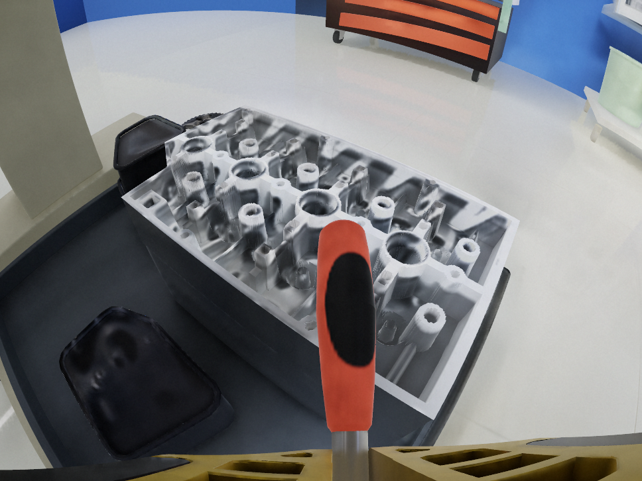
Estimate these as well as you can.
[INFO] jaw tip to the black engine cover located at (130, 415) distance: 284 mm
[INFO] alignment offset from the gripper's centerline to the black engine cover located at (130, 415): 182 mm to the left and 85 mm down
